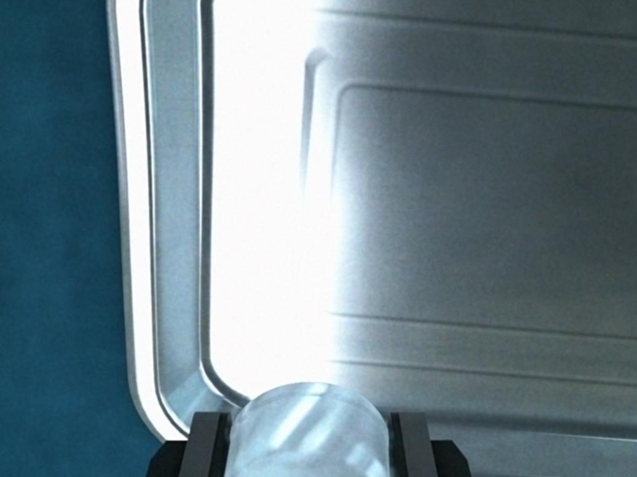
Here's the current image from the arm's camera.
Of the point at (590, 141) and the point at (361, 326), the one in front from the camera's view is the point at (590, 141).
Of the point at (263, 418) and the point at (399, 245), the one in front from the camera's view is the point at (263, 418).
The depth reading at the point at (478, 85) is 0.193 metres.
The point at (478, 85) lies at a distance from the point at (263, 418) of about 0.110 metres.
